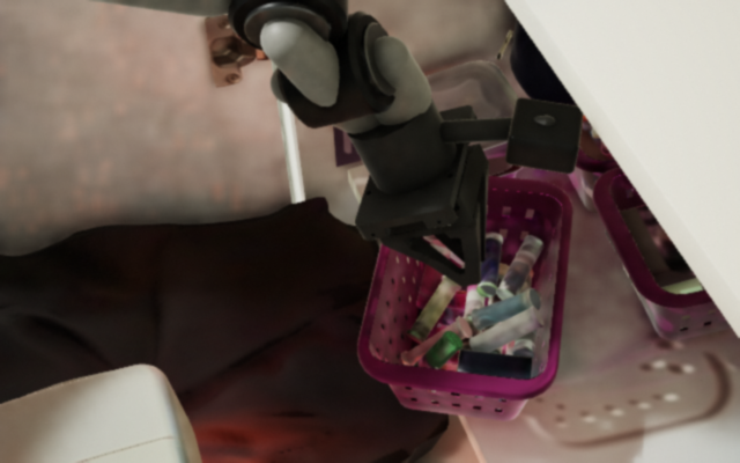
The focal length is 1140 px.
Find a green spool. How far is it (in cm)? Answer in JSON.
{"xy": [448, 351], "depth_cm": 81.5}
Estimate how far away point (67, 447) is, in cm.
59.6
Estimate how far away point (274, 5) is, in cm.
58.8
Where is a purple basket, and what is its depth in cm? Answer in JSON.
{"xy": [611, 193], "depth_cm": 87.3}
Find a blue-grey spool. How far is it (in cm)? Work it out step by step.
Location: (522, 300)
Edges: (471, 321), (538, 297)
Apparent span = √((538 − 471)² + (321 − 297)²) = 71 px
True span ≈ 5.3 cm
Distance = focal length × true span ÷ apparent span = 1140 × 5.3 ÷ 71 = 85.1 cm
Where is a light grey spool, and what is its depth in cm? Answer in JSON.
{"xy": [504, 328], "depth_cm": 81.4}
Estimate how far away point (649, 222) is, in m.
0.86
